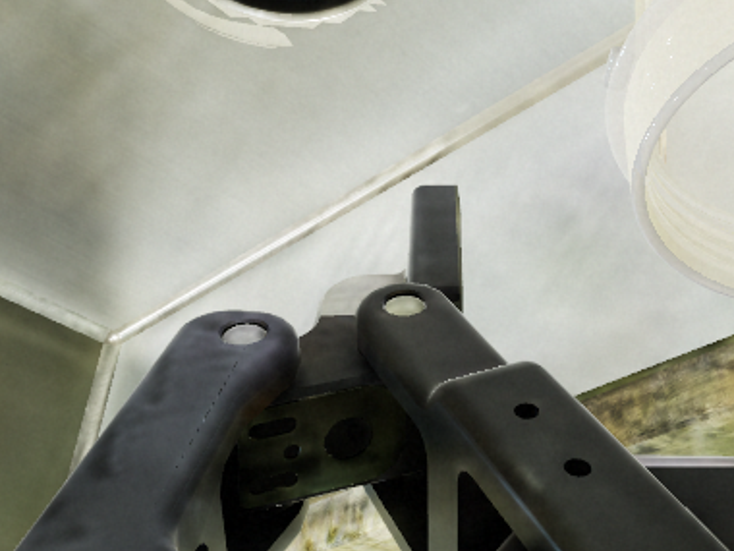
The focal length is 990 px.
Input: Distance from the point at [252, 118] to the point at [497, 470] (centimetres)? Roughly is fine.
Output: 34 cm
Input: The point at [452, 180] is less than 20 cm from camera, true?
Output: no
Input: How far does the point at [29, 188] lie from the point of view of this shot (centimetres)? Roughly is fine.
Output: 45 cm
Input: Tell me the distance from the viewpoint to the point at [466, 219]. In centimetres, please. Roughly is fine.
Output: 38 cm
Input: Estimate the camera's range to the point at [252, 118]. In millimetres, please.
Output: 411 mm
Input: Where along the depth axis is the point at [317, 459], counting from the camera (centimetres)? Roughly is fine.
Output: 12 cm
